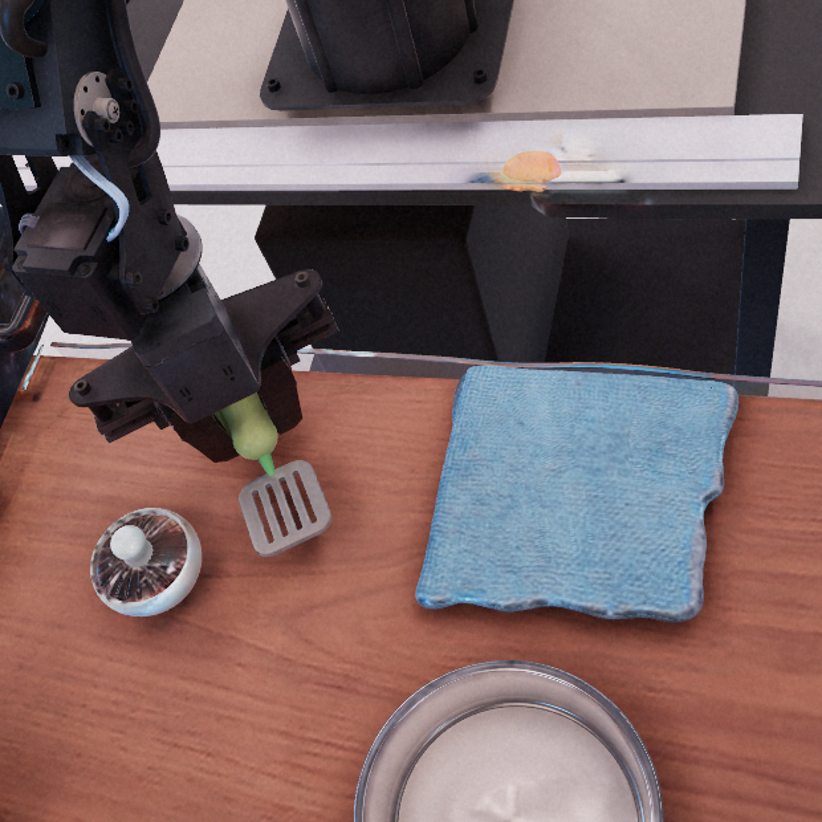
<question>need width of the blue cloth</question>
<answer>around 10.2cm</answer>
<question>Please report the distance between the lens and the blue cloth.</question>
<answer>around 37.8cm</answer>
